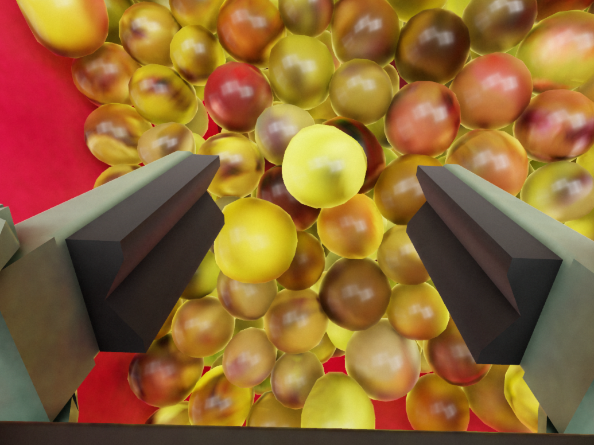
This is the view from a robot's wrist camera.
[request] which is deeper the jujube seen at (323,153) or point (381,16)
[reply] The more distant is point (381,16).
[request] farther from camera: point (84,90) or point (49,4)?
[reply] Probably point (84,90).
[request] depth check: point (167,310) vs point (162,154), which is farther
[reply] It would be point (162,154).
[request] Camera distance of point (144,45)?
[reply] 16.7 centimetres.
